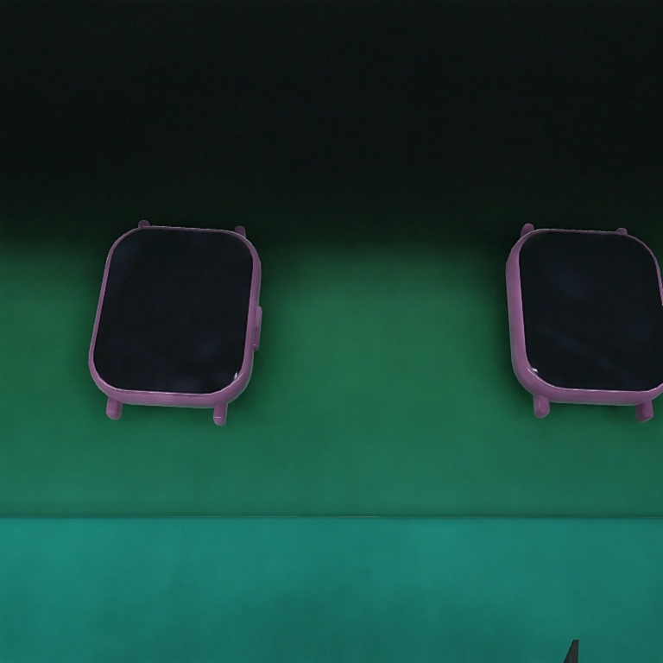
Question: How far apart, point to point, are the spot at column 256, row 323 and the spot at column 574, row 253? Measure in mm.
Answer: It comes to 80 mm.

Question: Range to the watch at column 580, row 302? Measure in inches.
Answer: Maybe 6.6 in.

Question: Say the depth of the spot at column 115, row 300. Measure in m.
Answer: Roughly 0.163 m from the viewpoint.

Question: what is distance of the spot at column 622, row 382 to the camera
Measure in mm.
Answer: Around 160 mm.

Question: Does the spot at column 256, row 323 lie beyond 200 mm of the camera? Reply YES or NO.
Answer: NO

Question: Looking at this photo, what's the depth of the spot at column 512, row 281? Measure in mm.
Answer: The spot at column 512, row 281 sits about 171 mm away.

